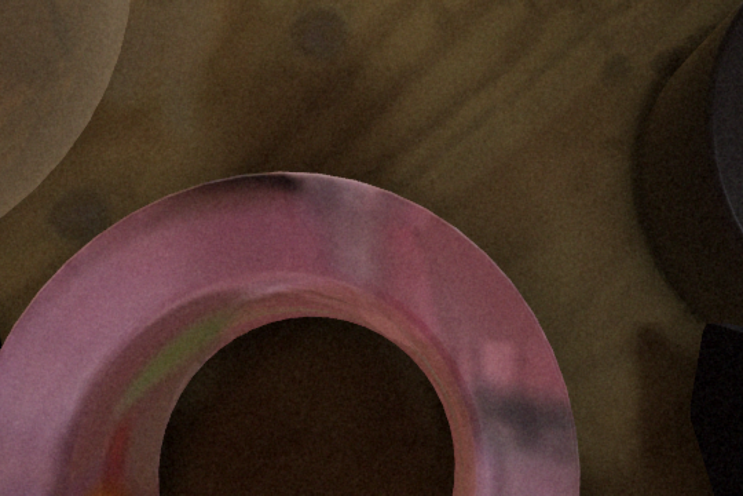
the point at (x=244, y=310) less than 0.3 inches from the end effector fingertips
a: No
b: Yes
a: No
Determine if the point at (x=157, y=474) is positioned left of the end effector.
a: Yes
b: No
a: Yes
In the wrist cam, what up/down offset separates the end effector's pointing axis from the point at (x=157, y=474)?
a: 1 inch up
b: 1 inch down
b: 1 inch down
